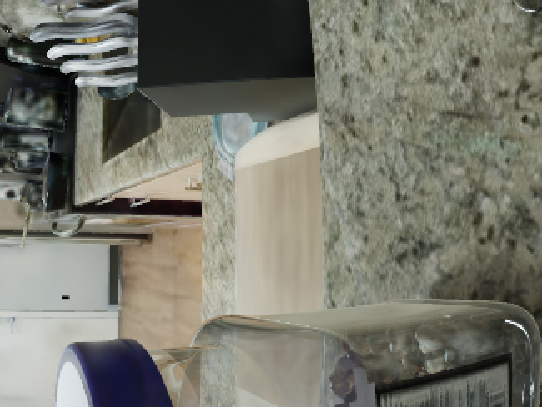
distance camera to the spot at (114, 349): 16.8 centimeters.
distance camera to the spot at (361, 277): 35.4 centimeters.
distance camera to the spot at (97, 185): 149.9 centimeters.
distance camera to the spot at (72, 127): 186.1 centimeters.
